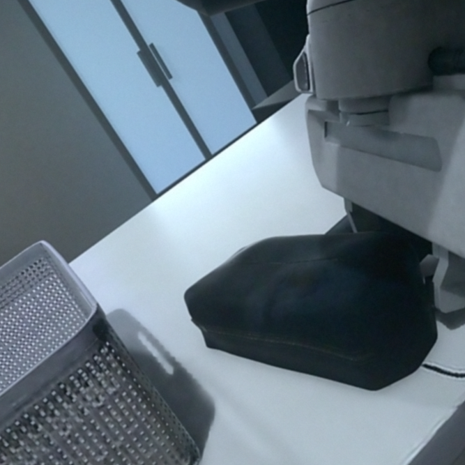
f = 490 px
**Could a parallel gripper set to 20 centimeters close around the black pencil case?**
Yes

